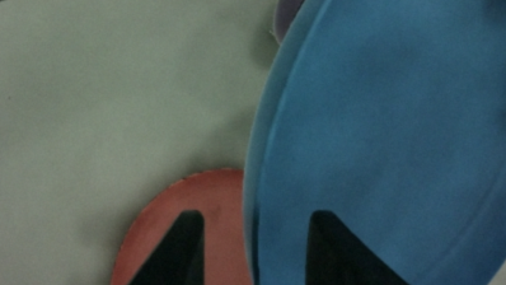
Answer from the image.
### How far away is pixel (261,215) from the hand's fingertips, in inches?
1.1 inches

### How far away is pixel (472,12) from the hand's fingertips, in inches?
5.5 inches

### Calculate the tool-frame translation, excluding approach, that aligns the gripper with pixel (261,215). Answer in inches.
right 0.1 inches / down 0.4 inches

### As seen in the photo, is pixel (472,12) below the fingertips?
no

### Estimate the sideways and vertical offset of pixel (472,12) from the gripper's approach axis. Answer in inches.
right 4.0 inches / up 2.0 inches

